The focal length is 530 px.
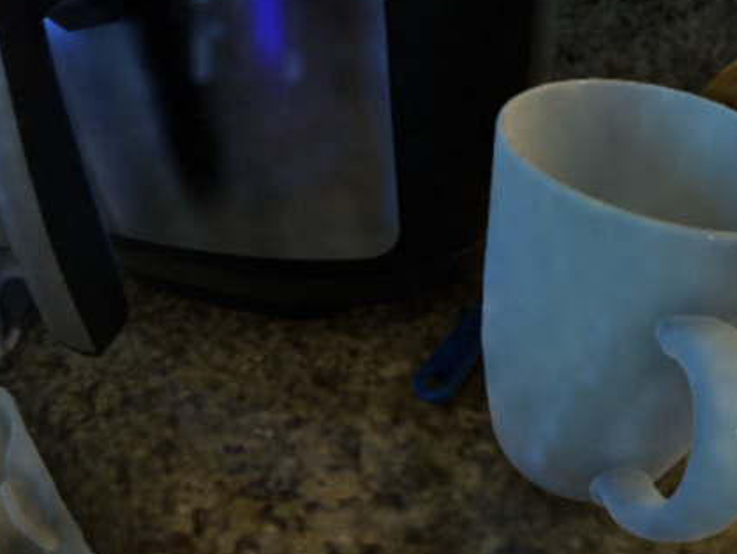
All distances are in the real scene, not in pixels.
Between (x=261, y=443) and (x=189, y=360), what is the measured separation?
6.4 cm

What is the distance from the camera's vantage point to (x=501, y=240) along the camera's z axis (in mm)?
128

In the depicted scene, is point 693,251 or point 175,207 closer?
point 693,251

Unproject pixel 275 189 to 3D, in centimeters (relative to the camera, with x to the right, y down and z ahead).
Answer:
(-3.2, -3.0, 18.2)

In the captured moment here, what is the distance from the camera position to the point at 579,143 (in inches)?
6.40

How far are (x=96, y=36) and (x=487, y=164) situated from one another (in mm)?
153

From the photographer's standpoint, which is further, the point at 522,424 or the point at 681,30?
the point at 681,30

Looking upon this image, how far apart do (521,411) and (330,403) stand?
0.09 metres

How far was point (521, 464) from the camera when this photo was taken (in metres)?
0.17

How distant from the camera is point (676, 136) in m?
0.15

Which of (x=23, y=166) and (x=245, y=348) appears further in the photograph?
(x=245, y=348)

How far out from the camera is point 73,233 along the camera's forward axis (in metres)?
0.15

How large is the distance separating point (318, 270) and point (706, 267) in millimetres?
147

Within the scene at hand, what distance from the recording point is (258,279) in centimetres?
22.0

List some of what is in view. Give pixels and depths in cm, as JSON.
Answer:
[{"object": "white mug", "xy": [640, 249], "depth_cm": 9.3}, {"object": "blue utensil", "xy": [468, 348], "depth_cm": 22.7}]

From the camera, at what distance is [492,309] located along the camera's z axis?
144 millimetres

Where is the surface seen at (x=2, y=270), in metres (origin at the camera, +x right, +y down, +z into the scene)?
(-0.232, -0.006, 0.284)

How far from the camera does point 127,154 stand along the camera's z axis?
0.19 m
